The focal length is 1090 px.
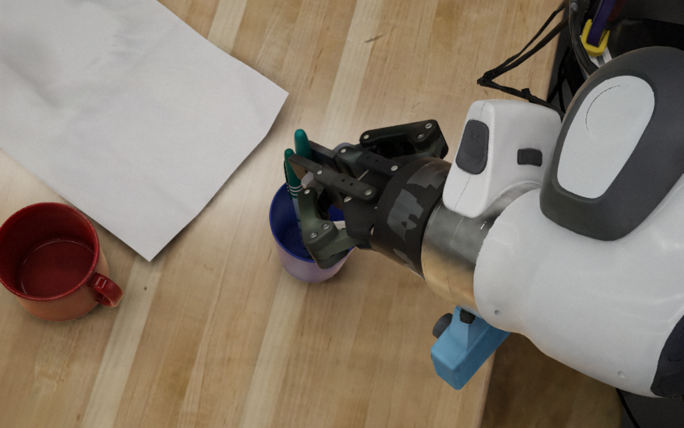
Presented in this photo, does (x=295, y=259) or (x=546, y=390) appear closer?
(x=295, y=259)

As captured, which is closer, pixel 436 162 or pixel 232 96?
pixel 436 162

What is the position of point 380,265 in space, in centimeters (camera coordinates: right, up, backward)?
(3.5, -4.7, -100.2)

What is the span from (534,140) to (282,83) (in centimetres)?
45.0

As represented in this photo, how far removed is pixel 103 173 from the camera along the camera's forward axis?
1007mm

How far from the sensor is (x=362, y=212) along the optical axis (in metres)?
0.72

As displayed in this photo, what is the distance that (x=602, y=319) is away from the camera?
55.3cm

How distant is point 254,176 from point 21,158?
0.703 ft

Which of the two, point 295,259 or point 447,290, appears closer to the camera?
point 447,290

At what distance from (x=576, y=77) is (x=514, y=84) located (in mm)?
103

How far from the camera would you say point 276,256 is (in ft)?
3.27

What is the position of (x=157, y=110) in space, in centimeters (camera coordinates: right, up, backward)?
(-17.4, 9.8, -103.2)

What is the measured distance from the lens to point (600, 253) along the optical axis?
1.853 feet

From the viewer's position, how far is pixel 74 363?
951mm

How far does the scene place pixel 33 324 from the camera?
959mm

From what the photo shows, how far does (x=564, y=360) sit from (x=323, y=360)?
0.41 meters

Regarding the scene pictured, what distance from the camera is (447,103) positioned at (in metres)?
1.06
